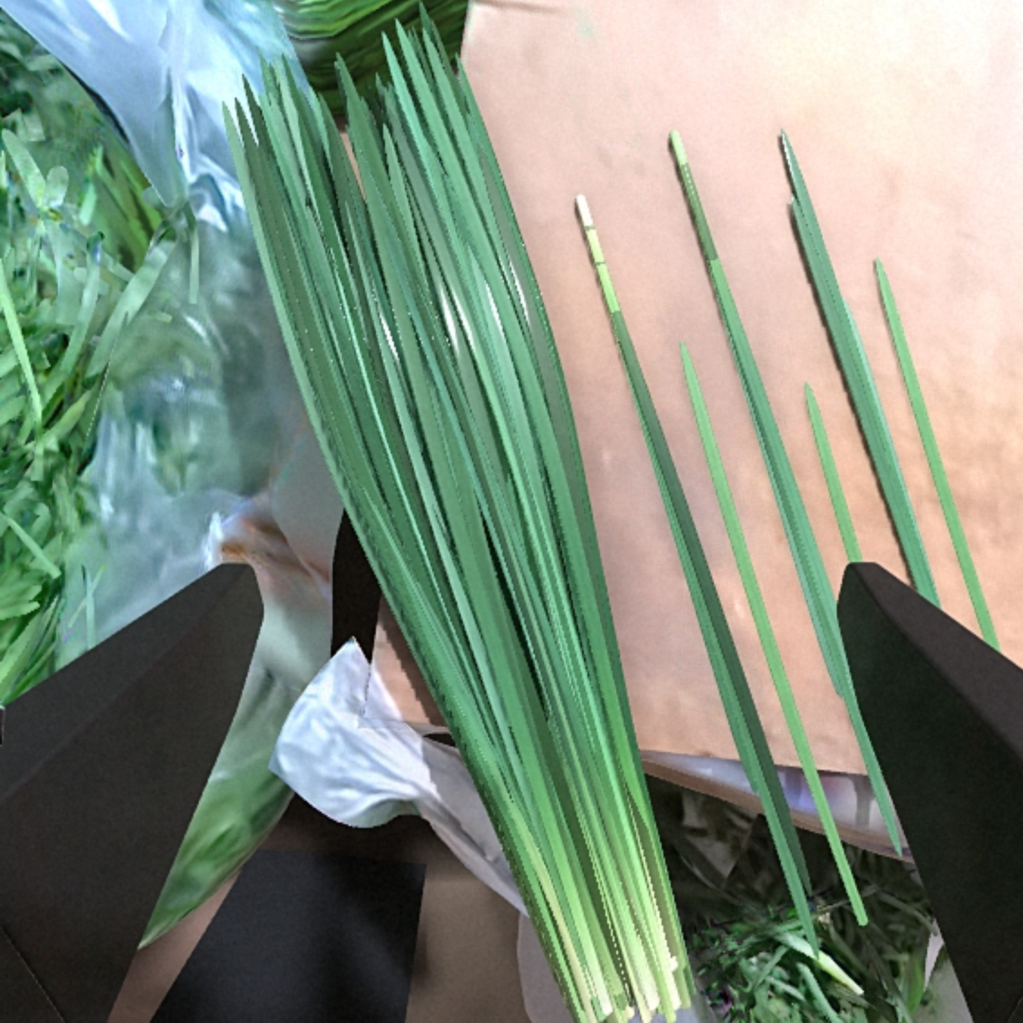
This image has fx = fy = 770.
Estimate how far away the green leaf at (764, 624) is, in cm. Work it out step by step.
Physical size ~ 23.2 cm
Edge pixels: (681, 358), (859, 925)
Size in pixels = sqrt((859 - 681)**2 + (925 - 358)**2) = 594 px
Distance = focal length * physical size / size in pixels = 770 * 23.2 / 594 = 30.1 cm
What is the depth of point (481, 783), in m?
0.268
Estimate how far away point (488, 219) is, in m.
0.274
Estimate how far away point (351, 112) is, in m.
0.267
